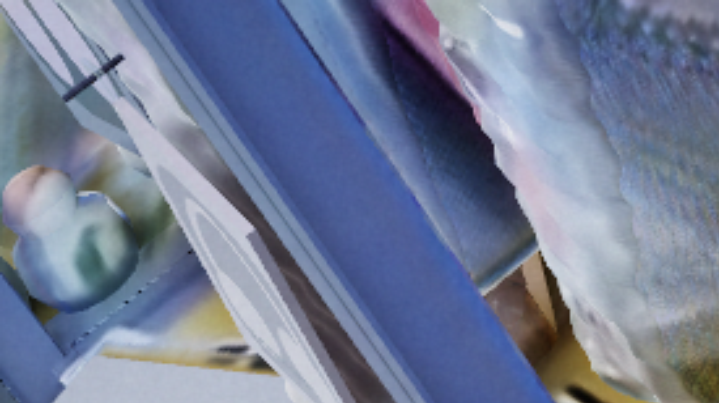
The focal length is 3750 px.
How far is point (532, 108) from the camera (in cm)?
103.7
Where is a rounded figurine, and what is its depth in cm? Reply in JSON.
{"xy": [71, 255], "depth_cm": 199.7}
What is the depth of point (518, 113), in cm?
104.3
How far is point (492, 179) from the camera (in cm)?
117.7
